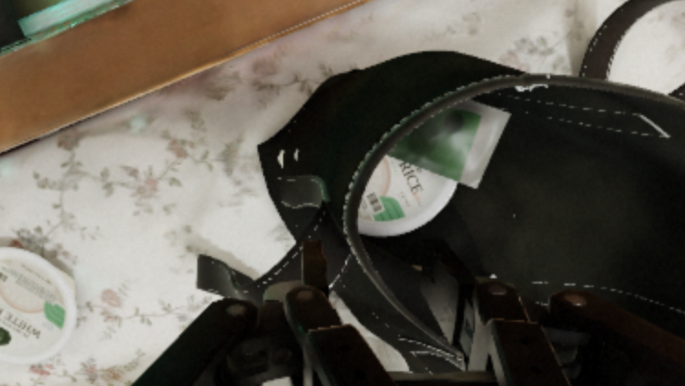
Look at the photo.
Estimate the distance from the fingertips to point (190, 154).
Close to 36.5 centimeters.
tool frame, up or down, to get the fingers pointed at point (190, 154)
Move the gripper down.
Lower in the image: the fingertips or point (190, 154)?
In the image, the fingertips appear lower than point (190, 154).
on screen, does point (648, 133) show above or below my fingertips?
In the photo, point (648, 133) is above the fingertips.
